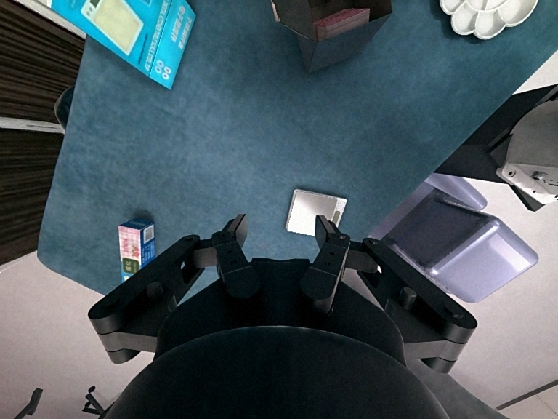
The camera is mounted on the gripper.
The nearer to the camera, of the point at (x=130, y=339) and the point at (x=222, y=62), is the point at (x=130, y=339).
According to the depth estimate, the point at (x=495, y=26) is 28.8 cm from the camera.
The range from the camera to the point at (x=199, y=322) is 5.7 cm.
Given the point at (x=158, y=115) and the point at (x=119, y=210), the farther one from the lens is the point at (x=119, y=210).
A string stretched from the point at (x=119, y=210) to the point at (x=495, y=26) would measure 84.8 cm.
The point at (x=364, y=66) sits 31.4 cm from the camera.
